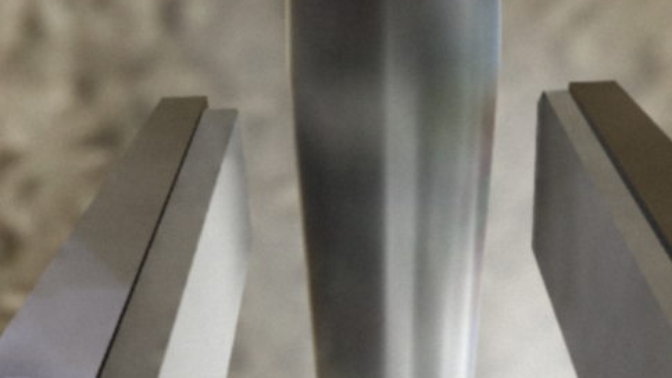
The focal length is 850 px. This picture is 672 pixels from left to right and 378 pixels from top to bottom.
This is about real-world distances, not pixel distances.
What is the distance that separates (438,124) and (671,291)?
2.2 centimetres

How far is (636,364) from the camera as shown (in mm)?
50

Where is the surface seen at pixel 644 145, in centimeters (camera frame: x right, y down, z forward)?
(2.3, -0.3, 6.4)

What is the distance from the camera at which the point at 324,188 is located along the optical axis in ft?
0.223

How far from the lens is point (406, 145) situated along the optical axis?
63 mm

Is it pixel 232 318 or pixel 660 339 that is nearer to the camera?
pixel 660 339

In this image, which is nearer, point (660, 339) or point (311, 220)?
point (660, 339)

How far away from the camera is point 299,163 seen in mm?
71

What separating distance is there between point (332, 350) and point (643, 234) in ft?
0.109

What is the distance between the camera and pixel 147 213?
58mm

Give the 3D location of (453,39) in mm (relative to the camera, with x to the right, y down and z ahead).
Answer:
(8, -11, 61)

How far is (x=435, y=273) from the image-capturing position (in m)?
0.070

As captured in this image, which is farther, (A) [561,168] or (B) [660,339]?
(A) [561,168]

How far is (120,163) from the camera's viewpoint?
65 millimetres

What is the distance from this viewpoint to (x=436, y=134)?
0.208 ft

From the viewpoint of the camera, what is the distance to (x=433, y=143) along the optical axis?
0.064 meters

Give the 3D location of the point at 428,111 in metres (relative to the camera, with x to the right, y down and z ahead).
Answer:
(0.007, -0.006, 0.062)

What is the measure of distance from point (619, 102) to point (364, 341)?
0.097 feet
